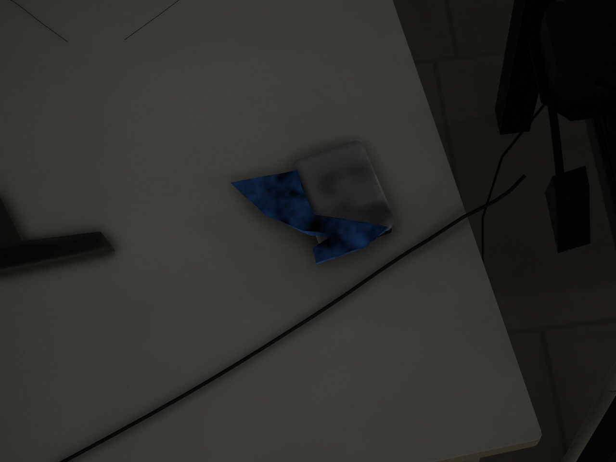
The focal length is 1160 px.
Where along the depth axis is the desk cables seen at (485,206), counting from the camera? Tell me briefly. Somewhere near 1064 millimeters.
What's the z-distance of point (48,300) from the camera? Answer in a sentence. It's roughly 1072 millimeters from the lens.
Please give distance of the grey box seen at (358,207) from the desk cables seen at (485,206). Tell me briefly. Roughly 117 millimeters.
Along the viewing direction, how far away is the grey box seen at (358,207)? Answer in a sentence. The depth is 1054 millimeters.
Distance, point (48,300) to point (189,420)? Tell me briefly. 178 millimeters or so.
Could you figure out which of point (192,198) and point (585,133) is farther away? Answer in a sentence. It's point (585,133).
